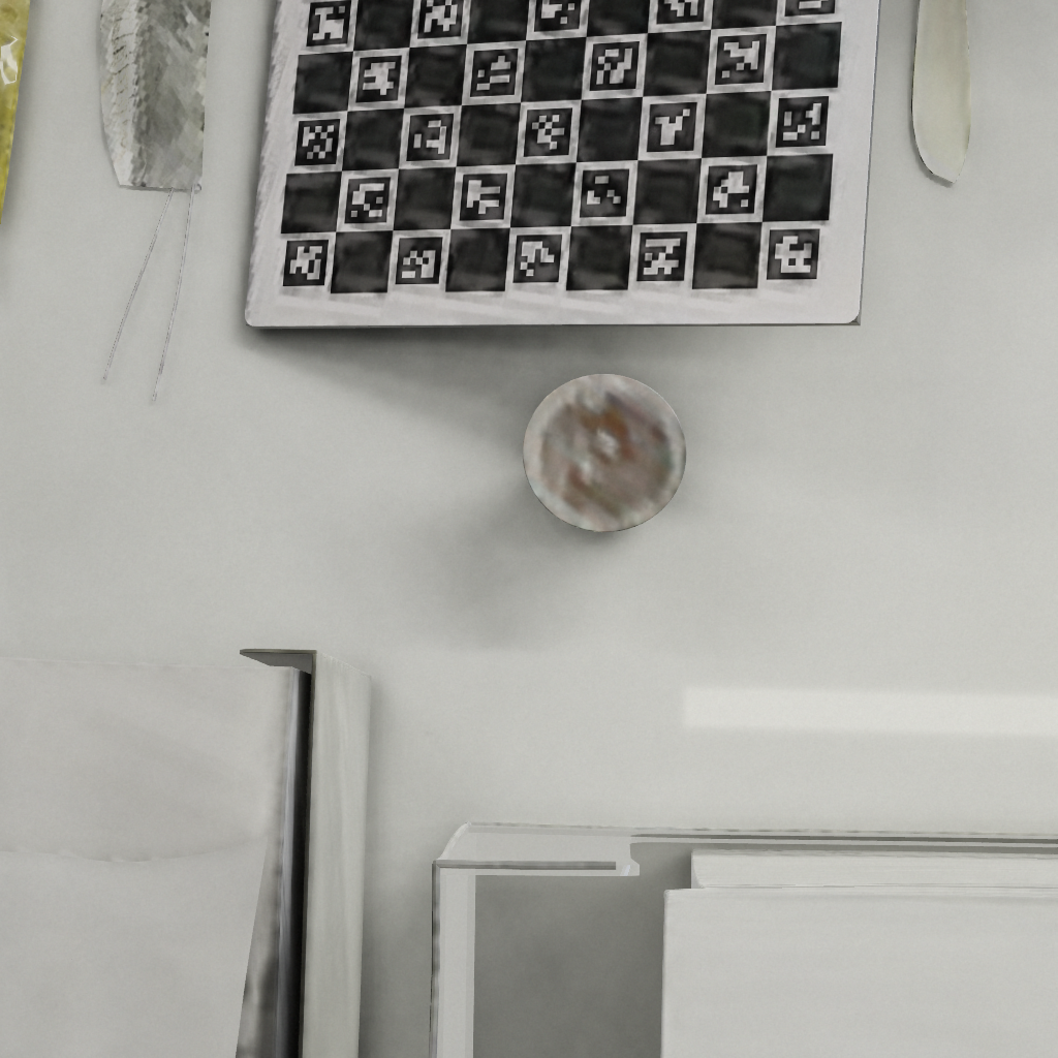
Question: Pick the farther one: the grey upright panel at pixel (335, 690) or the cream knife.
Answer: The cream knife is further away.

Question: How about the small round container, does it exceed 2 cm across?
Answer: yes

Question: how far the small round container at pixel (618, 466) from the cream knife at pixel (940, 79)
Answer: Somewhere around 17.5 cm.

Question: Find the distance between the small clear packet at pixel (167, 68) and the camera.
Answer: About 66.2 cm.

Question: Looking at this photo, what's the depth of the small round container?
Answer: It's about 60.0 cm away.

